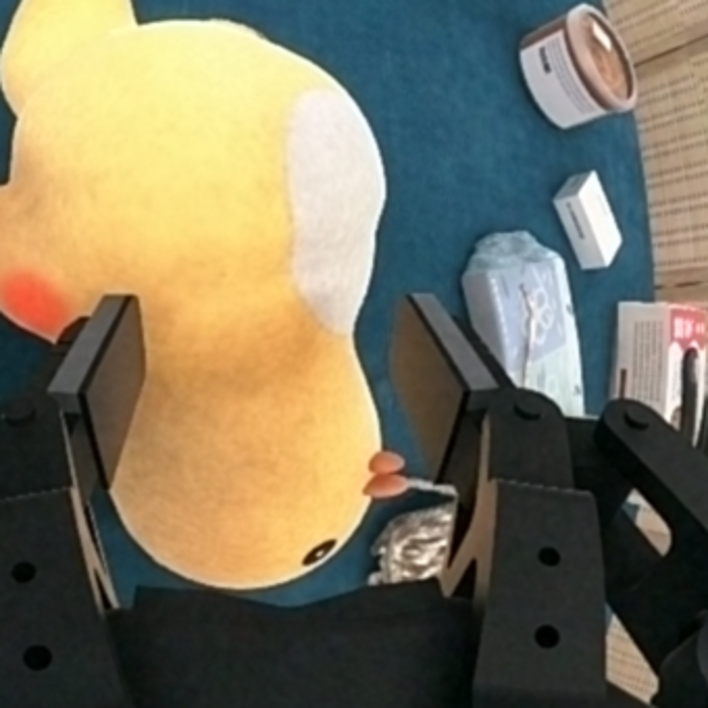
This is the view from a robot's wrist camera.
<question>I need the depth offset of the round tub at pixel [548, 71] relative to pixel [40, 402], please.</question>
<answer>About 242 millimetres further away.</answer>
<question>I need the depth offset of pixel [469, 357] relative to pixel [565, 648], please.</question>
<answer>About 50 millimetres further away.</answer>
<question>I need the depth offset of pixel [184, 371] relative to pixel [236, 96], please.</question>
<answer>About 22 millimetres further away.</answer>
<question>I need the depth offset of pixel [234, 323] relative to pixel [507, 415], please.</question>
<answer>About 40 millimetres further away.</answer>
